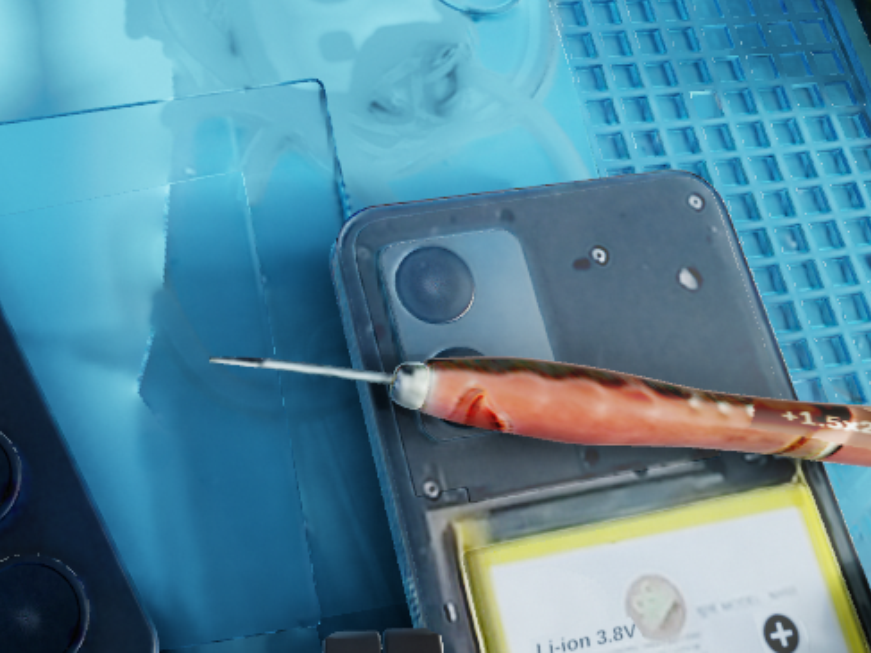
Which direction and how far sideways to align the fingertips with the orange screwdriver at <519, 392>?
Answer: Right by 2.2 centimetres
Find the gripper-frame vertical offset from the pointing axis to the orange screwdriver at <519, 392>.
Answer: Up by 3.3 centimetres
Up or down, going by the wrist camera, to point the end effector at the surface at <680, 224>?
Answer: Up
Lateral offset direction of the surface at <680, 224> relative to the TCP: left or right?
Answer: Right
